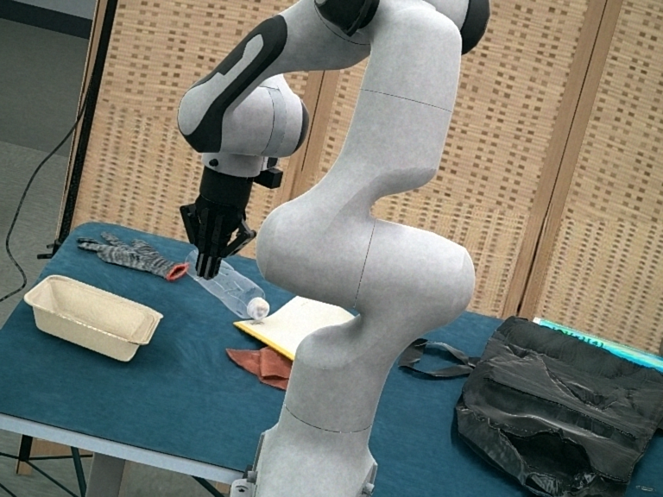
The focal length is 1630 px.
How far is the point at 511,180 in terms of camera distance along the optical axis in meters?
3.145

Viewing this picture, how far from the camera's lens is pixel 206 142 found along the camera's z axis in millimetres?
2207

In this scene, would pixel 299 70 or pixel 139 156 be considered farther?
pixel 139 156

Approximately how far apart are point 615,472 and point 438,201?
105.3cm

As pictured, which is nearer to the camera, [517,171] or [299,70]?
[299,70]

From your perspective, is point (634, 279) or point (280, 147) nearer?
point (280, 147)

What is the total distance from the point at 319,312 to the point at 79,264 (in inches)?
15.42

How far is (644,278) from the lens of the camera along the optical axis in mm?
3066

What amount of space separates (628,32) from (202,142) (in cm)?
108.7

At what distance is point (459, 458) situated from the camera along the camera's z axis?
2.258 m

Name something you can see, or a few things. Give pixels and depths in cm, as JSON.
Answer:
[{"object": "grey glove", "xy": [145, 261], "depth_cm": 262.4}, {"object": "beige container", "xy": [54, 312], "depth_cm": 229.2}, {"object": "black bag", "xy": [597, 402], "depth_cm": 244.4}]

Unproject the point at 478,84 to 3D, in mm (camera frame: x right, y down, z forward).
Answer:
(280, -313, 3102)

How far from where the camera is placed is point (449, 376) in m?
2.500

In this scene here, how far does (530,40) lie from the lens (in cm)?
305.3

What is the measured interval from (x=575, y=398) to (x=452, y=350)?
0.226 meters

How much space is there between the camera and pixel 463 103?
122.89 inches

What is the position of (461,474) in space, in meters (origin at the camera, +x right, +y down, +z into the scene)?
(0.176, 0.307, 2.215)

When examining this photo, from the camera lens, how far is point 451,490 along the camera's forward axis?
2168 mm
